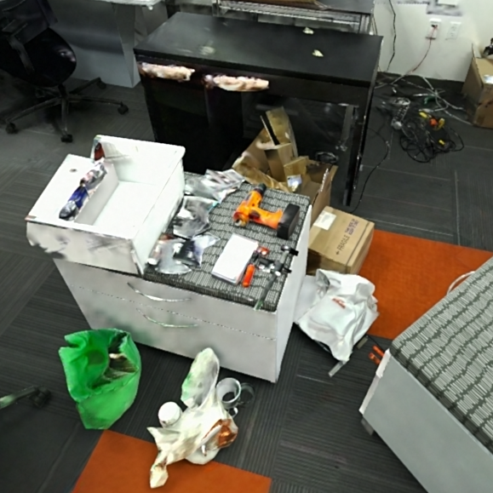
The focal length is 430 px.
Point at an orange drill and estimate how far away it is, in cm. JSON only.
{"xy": [279, 220], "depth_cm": 136.9}
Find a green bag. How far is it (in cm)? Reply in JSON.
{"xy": [90, 372], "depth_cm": 140.1}
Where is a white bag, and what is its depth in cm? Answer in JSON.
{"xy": [194, 437], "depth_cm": 138.1}
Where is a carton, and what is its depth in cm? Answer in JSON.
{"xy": [491, 84], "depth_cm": 275.3}
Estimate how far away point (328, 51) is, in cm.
203.9
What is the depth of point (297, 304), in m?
1.738
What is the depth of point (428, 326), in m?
1.165
